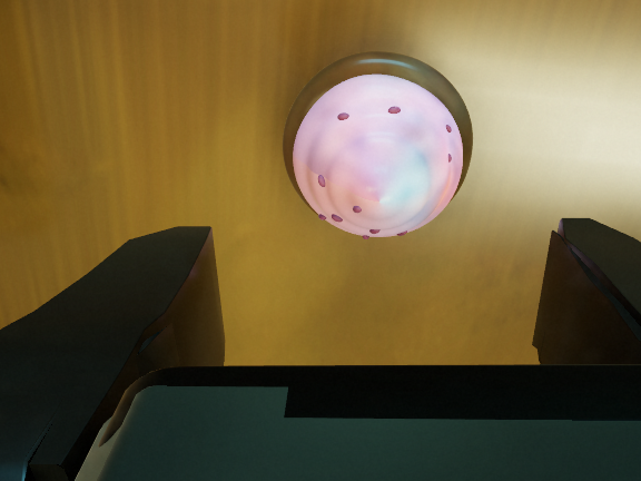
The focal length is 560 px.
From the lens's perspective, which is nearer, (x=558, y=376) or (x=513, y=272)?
(x=558, y=376)

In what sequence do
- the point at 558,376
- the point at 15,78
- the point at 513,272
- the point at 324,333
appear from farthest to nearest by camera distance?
the point at 324,333 > the point at 513,272 > the point at 15,78 > the point at 558,376

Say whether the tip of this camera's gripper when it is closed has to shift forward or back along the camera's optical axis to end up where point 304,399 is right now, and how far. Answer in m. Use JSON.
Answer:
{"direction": "back", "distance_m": 0.073}

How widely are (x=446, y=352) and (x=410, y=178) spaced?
112 millimetres

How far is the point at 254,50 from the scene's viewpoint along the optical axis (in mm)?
163

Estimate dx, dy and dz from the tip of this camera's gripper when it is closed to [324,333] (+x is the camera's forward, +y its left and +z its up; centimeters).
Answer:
(12.2, 0.8, -3.0)

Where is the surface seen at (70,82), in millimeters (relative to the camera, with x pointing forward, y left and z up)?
(172, 75, 47)

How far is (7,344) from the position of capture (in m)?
0.059

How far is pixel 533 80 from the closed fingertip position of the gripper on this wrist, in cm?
10.1

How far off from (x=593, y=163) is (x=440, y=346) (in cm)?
8.9

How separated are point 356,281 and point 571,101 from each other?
9.3cm

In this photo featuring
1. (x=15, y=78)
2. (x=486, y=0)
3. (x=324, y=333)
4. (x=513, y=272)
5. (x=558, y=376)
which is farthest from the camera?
(x=324, y=333)

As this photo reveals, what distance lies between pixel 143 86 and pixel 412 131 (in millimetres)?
90

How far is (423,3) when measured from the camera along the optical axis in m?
0.152

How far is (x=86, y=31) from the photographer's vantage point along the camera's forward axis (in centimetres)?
16.4

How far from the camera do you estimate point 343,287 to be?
20.4cm

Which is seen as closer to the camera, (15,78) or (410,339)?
(15,78)

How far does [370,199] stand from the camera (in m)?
0.123

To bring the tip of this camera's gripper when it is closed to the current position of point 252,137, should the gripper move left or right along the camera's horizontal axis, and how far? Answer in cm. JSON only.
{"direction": "left", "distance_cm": 3.1}

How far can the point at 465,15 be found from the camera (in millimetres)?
153

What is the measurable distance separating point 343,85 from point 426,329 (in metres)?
0.112

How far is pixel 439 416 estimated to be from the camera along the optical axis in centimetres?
1.9

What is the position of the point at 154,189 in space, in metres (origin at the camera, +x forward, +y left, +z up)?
(0.189, 0.055, 0.017)

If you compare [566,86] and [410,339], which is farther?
[410,339]

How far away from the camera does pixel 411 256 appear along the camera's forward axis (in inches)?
7.66

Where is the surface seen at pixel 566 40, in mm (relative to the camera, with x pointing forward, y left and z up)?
(154, -70, 57)

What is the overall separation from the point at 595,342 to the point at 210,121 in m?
0.137
